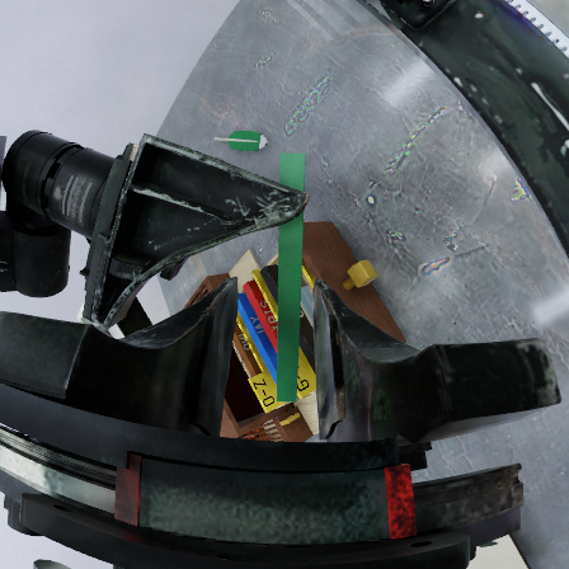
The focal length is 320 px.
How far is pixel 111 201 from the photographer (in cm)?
15.2

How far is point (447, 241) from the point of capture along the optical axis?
0.290 metres

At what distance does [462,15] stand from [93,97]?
2.229 ft

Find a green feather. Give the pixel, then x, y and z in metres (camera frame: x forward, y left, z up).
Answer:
(240,141), at (0.465, 0.069, 0.221)

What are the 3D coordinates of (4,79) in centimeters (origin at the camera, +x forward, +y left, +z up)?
(35.5, 53.4, 37.2)

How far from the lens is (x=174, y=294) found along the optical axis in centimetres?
69.0

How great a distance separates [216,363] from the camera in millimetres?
105

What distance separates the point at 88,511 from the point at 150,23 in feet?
2.293

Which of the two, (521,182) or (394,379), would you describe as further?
(521,182)

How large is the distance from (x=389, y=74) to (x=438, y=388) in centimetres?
36.9

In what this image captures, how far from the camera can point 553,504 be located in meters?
0.218

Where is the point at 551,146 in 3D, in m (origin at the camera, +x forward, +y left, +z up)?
(0.198, -0.238, 0.117)

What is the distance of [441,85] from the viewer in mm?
257

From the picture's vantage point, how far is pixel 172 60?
539mm

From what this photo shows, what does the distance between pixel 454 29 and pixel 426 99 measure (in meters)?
0.089

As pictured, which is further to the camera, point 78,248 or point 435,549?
point 78,248

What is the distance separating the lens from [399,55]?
10.93 inches

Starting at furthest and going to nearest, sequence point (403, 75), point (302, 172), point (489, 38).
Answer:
point (403, 75) → point (489, 38) → point (302, 172)
